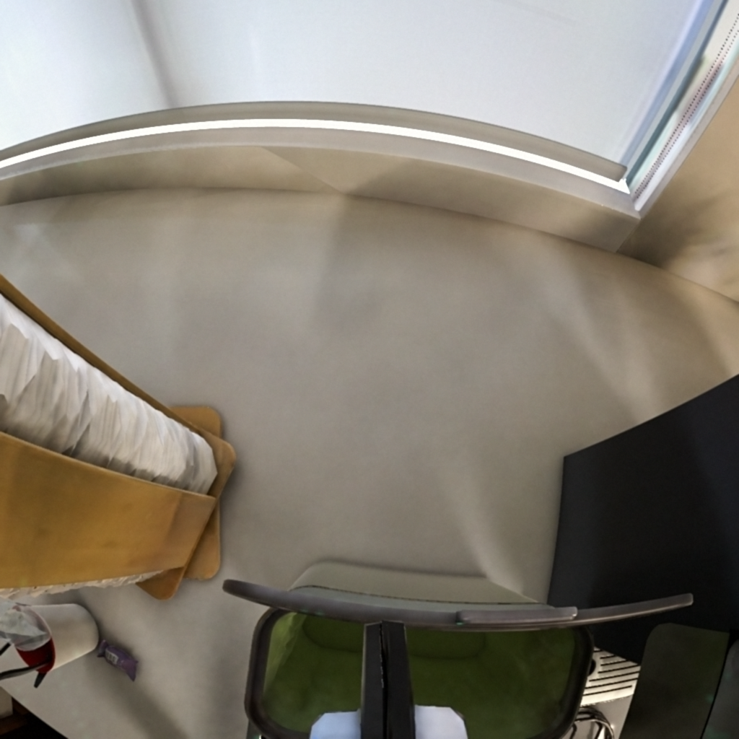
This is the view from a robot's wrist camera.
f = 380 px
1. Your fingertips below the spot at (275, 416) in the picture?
yes
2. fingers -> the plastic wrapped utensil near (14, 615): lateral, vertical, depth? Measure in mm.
353 mm to the left / 190 mm down / 45 mm forward
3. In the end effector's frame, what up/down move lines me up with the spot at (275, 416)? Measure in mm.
114 mm down
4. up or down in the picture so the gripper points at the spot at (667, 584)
down
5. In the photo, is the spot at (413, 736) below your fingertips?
yes
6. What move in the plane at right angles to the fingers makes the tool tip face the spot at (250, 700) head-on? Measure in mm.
85 mm to the left / 169 mm down
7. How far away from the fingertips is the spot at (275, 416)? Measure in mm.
404 mm
